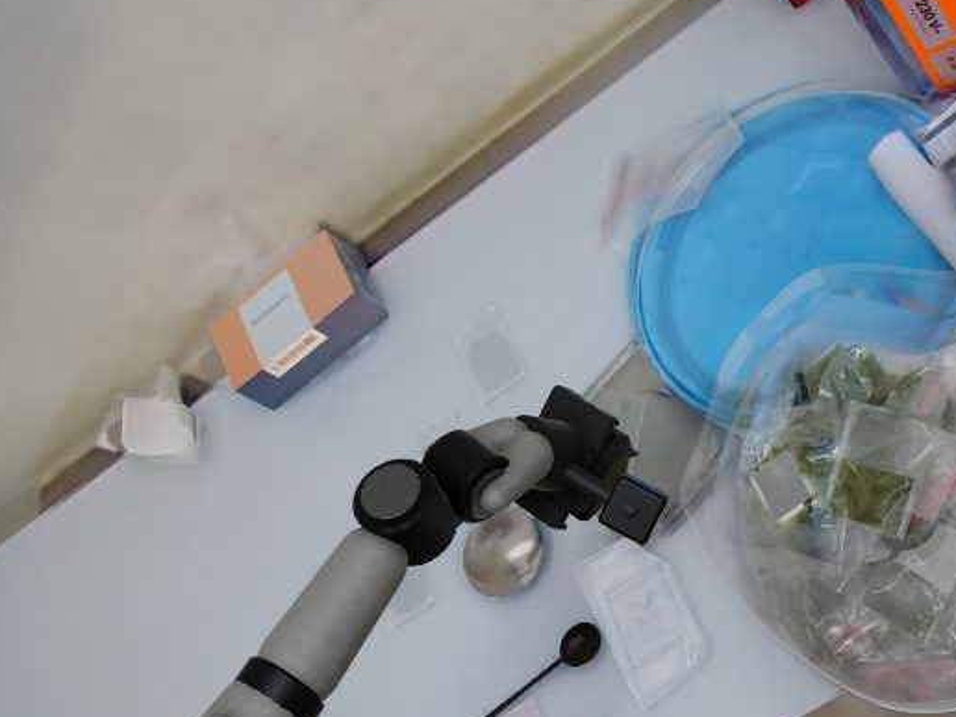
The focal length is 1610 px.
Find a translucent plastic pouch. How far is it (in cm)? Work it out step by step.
Position in the image: (656, 645)
Opposite edges: (609, 545), (678, 683)
Span in pixels = √((678 - 609)² + (683 - 545)²) = 154 px
Real span ≈ 14.5 cm
Depth = focal length · real span / span in pixels = 1610 · 14.5 / 154 = 151.6 cm
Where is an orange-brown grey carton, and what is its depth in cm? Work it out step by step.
Position in the image: (302, 315)
Opposite edges: (229, 377), (366, 265)
Span in pixels = √((366 - 229)² + (377 - 265)²) = 177 px
Real span ≈ 19.1 cm
Depth = focal length · real span / span in pixels = 1610 · 19.1 / 177 = 173.7 cm
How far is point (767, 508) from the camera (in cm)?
124.8
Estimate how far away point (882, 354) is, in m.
1.230
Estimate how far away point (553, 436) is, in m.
1.250
